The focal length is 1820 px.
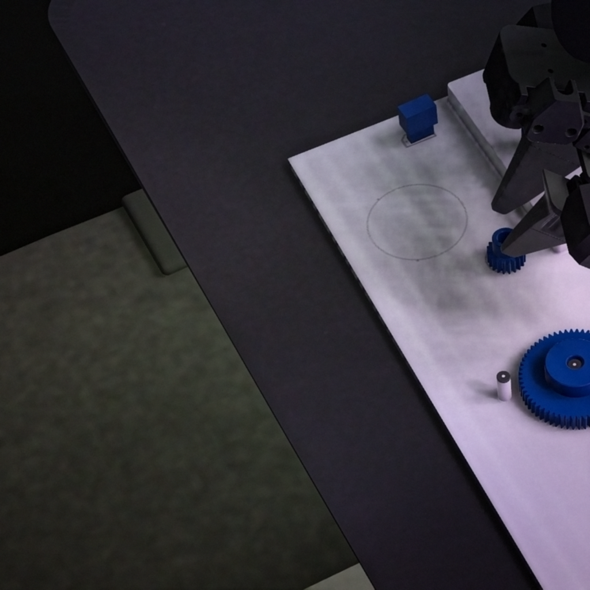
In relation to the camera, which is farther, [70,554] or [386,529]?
[70,554]

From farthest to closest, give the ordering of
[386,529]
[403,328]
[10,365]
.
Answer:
[10,365] → [403,328] → [386,529]

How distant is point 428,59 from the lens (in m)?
1.205

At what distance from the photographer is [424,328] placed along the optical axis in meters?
1.056

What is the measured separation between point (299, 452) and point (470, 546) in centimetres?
11.4

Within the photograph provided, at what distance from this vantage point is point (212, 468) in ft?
6.778

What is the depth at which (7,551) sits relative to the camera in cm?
203.0

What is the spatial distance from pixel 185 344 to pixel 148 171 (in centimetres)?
102.2

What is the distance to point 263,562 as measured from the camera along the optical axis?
1.980 meters

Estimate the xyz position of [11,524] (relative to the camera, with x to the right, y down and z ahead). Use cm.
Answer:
(-32.0, 25.9, 205.2)

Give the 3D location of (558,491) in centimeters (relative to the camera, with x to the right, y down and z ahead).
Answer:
(14.1, 10.6, 97.5)

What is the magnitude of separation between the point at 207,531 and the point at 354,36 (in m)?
0.910

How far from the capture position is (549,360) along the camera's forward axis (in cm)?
100.5

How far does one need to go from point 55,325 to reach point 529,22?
1276 millimetres

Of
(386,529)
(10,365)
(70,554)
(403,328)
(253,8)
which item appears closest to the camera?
(386,529)

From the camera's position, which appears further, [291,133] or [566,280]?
[291,133]

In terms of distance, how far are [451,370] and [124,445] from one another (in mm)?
1112

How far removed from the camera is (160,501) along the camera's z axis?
2046mm

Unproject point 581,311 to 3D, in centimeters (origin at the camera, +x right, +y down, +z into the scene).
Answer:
(16.5, 1.0, 104.9)

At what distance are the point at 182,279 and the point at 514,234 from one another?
1246mm

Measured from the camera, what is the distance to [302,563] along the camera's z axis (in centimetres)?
197.3

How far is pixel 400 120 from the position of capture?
1142mm
